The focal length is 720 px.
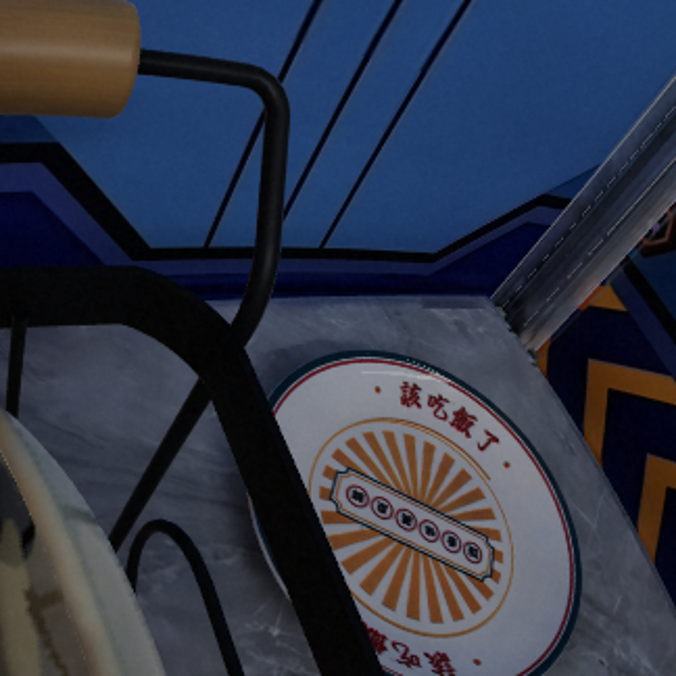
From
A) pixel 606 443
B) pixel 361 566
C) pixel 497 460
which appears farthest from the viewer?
pixel 606 443

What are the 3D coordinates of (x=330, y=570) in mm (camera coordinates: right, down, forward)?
(-1, 36, 110)

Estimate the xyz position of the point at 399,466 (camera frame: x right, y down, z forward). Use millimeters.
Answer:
(30, 61, 342)

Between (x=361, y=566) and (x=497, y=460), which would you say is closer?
(x=361, y=566)

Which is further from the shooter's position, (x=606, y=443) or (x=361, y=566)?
(x=606, y=443)

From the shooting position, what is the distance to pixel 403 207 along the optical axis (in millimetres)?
418

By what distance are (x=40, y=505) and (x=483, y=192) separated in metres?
0.384

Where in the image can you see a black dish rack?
[26, 61]

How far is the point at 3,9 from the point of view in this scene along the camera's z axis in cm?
9.2

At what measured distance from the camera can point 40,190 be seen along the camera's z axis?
0.294m

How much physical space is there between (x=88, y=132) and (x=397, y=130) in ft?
0.513

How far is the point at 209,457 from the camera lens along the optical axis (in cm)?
30.7

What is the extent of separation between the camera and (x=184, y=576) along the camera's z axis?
262 mm

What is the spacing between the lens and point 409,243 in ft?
1.473

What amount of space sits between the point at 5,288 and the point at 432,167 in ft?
1.026

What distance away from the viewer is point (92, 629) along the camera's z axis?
84 millimetres

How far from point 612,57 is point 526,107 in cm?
6.1

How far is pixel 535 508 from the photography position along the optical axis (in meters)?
0.360
